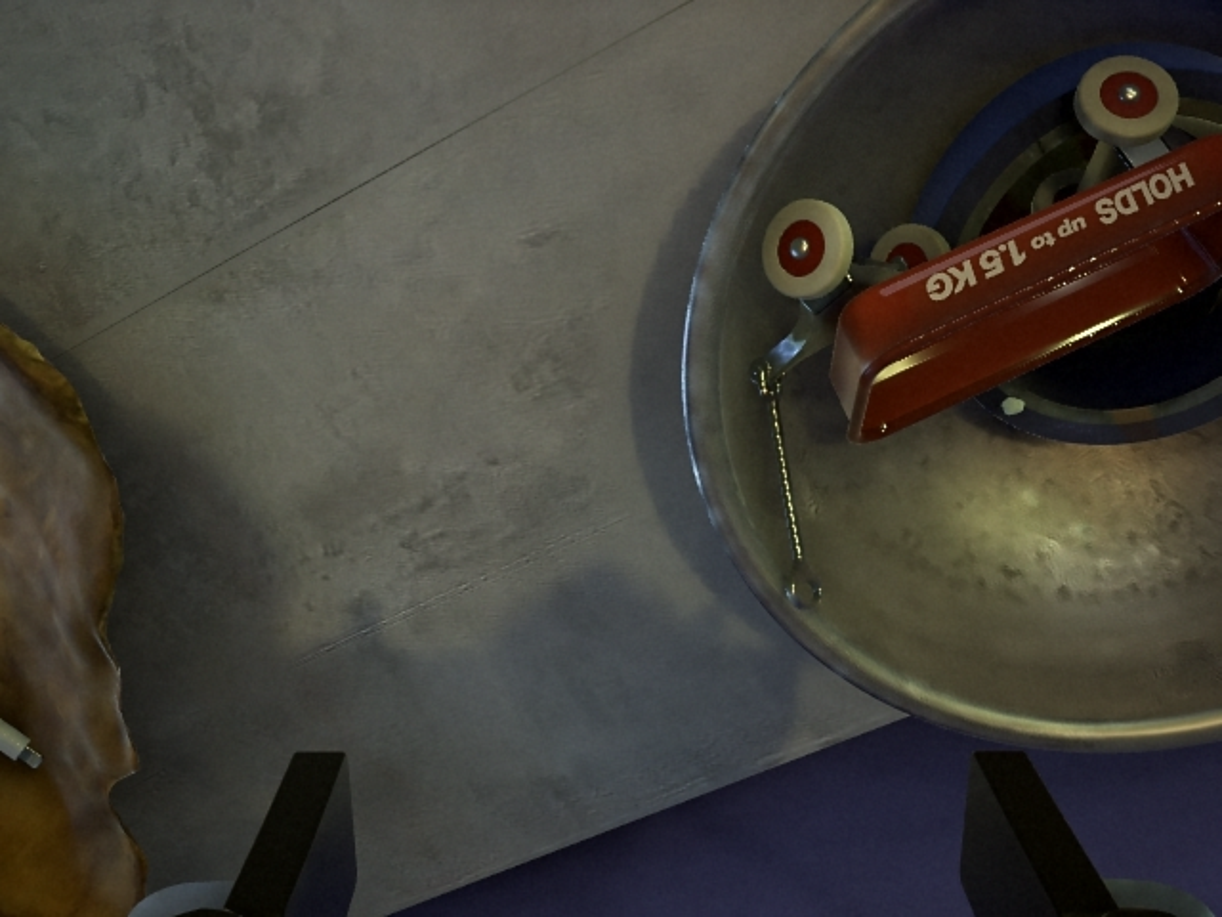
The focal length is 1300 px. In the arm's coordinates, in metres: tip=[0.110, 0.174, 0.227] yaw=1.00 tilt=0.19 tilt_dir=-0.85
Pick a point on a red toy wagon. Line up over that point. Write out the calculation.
Red toy wagon: pixel (1131, 264)
Going straight down, the gripper lands at: (670, 324)
Offset right in the image ~ 0.110 m
Offset up in the image ~ 0.028 m
Image right, in the arm's axes = (cos(yaw), sin(yaw)) = (cos(1.00), sin(1.00)) = (0.540, 0.841)
Image up, in the arm's axes = (-sin(yaw), cos(yaw)) = (-0.841, 0.540)
Move = offset right * image right + offset up * image up = 0.110 * (0.540, 0.841) + 0.028 * (-0.841, 0.540) = (0.036, 0.108) m
Goal = tip + move = (0.110, 0.174) + (0.036, 0.108) = (0.146, 0.282) m
Length of the move = sqrt(0.036**2 + 0.108**2) = 0.114 m
Already lined up (within 0.02 m)? 0.114 >= 0.02, so no
